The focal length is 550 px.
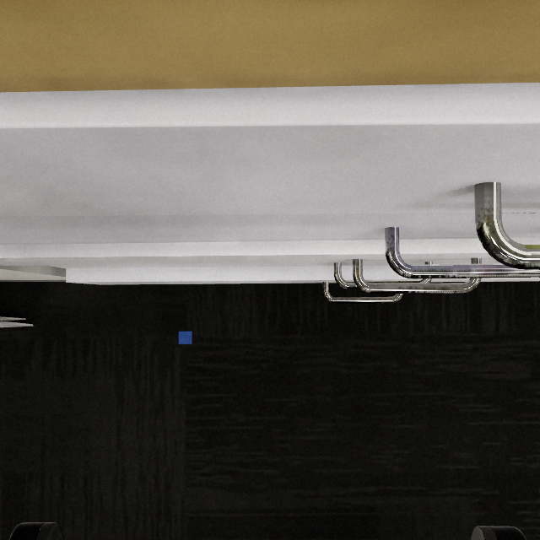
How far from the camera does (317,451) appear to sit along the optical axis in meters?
0.935

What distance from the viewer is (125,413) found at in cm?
94.0

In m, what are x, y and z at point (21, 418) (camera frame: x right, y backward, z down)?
(-0.426, -0.941, 0.254)

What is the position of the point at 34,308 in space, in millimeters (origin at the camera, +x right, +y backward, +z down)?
(-409, -951, 67)

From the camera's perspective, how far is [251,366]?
94.4 centimetres

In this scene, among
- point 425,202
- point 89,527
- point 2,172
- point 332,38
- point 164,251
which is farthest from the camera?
point 89,527

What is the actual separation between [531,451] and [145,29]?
1.028m

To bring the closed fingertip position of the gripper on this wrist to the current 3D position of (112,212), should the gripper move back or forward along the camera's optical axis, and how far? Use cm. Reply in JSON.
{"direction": "forward", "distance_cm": 13.2}

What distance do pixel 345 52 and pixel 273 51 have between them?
12 millimetres

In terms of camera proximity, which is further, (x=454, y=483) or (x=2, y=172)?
(x=454, y=483)

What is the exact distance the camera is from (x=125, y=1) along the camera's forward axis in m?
0.076

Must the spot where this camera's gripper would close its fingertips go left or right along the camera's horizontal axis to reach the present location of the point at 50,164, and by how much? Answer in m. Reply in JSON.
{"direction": "left", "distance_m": 0.061}

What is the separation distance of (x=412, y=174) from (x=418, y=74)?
0.070 metres

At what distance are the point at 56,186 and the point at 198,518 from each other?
872 mm

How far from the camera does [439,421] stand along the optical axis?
3.074ft

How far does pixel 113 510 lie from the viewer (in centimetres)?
93.1

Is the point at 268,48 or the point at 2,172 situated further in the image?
the point at 2,172

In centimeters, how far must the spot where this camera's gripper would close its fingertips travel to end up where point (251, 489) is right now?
88.1

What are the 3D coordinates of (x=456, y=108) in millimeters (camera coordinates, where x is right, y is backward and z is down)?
(41, -119, -35)

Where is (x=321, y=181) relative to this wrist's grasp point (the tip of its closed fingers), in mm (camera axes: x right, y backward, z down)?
(18, -67, -78)

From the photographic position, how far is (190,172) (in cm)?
16.5

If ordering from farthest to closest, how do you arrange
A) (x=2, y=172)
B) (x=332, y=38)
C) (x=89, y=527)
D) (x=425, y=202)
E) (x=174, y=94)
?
1. (x=89, y=527)
2. (x=425, y=202)
3. (x=2, y=172)
4. (x=174, y=94)
5. (x=332, y=38)

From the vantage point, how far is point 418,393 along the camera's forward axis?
94.0cm

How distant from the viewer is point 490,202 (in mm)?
183

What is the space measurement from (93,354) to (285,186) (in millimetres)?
837

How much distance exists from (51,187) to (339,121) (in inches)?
4.44

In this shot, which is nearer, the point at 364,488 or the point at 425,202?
the point at 425,202
